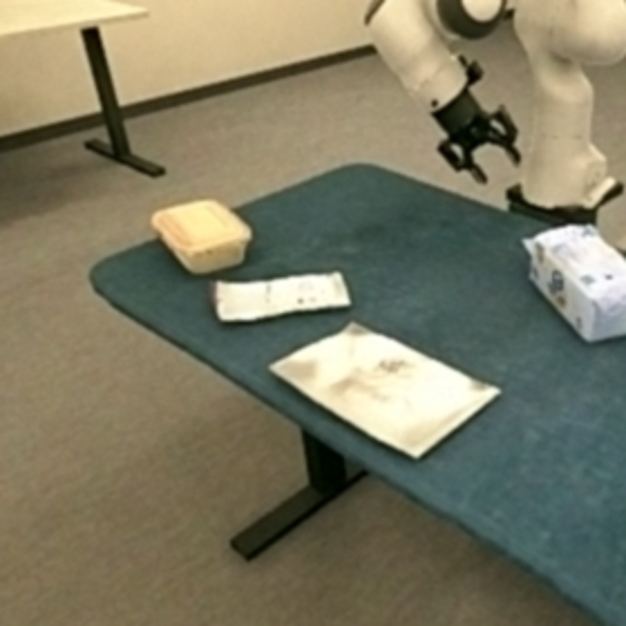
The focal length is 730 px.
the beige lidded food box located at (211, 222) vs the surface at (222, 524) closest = beige lidded food box located at (211, 222)
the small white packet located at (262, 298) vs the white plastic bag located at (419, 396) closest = white plastic bag
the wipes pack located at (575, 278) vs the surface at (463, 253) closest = wipes pack located at (575, 278)
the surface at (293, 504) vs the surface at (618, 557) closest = surface at (618, 557)
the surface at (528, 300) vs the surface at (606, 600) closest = surface at (606, 600)
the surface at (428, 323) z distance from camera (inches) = 45.8
